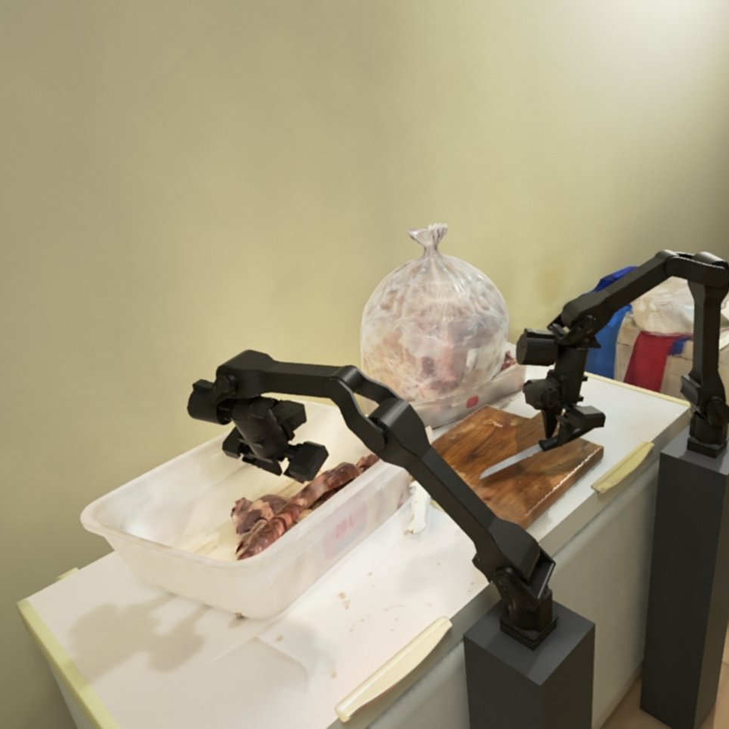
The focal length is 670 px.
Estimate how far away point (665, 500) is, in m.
1.437
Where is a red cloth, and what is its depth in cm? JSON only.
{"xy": [657, 350], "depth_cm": 182.8}
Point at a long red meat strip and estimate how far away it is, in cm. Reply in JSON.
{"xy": [279, 526], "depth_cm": 115.6}
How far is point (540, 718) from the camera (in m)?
0.940
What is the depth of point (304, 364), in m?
0.983
